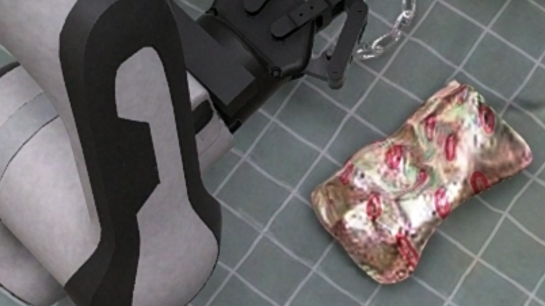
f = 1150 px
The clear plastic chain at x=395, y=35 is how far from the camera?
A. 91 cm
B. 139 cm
A
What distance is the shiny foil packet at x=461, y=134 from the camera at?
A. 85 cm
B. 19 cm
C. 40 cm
A
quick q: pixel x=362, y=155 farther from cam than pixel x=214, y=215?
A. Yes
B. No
A
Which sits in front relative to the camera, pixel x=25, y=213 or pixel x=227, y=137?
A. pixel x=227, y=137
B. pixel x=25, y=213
B
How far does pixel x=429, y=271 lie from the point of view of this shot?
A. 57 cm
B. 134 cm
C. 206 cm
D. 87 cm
D
